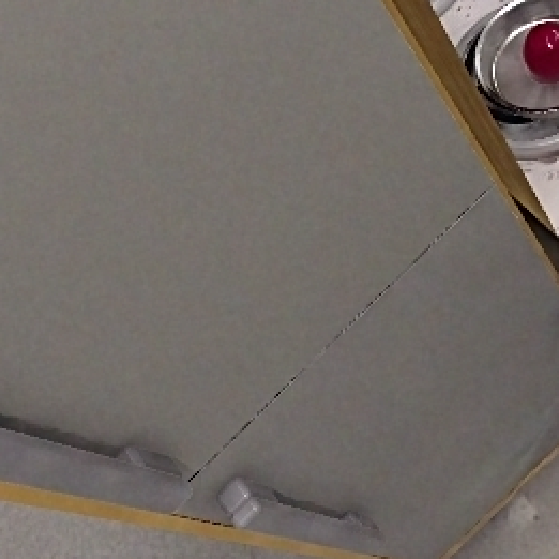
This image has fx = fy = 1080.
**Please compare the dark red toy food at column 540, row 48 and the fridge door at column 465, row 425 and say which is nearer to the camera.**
dark red toy food

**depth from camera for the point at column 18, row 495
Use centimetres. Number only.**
56.0

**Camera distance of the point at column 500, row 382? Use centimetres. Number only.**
93.3

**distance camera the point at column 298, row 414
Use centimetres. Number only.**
71.3

